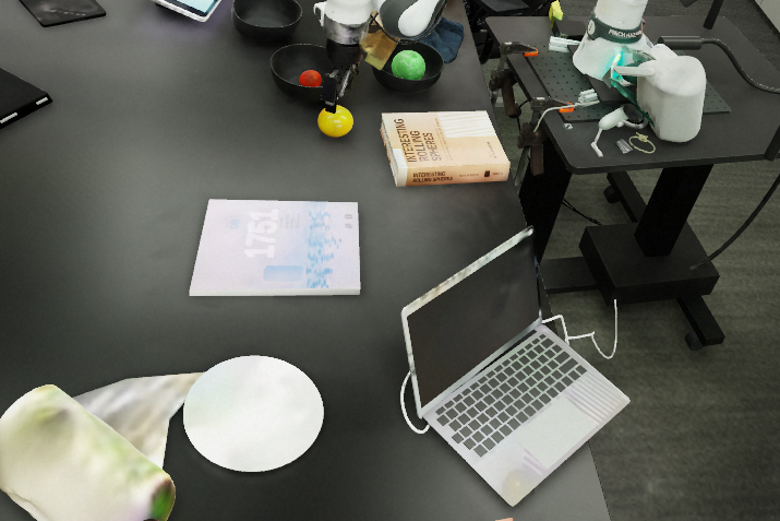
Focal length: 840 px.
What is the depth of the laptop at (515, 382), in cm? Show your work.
Actual size ≈ 34.5 cm
Edges: (448, 279), (566, 460)
Size in pixels = sqrt((566 - 448)^2 + (460 - 279)^2) = 216 px
Distance = focal length * actual size / size in pixels = 840 * 34.5 / 216 = 134.2 cm
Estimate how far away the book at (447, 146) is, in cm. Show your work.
Actual size ≈ 25.0 cm
Edges: (386, 150), (500, 144)
Size in pixels = sqrt((500 - 386)^2 + (150 - 144)^2) = 114 px
Distance = focal length * actual size / size in pixels = 840 * 25.0 / 114 = 184.2 cm
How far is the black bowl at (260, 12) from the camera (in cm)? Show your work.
Actual size ≈ 16.7 cm
Edges: (231, 15), (301, 15)
Size in pixels = 301 - 231 = 70 px
Distance = focal length * actual size / size in pixels = 840 * 16.7 / 70 = 200.4 cm
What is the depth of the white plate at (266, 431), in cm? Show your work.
Actual size ≈ 20.5 cm
Edges: (183, 413), (323, 413)
Size in pixels = 323 - 183 = 140 px
Distance = focal length * actual size / size in pixels = 840 * 20.5 / 140 = 123.0 cm
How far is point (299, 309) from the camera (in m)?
1.460
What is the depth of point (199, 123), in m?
1.762
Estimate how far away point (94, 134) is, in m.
1.672
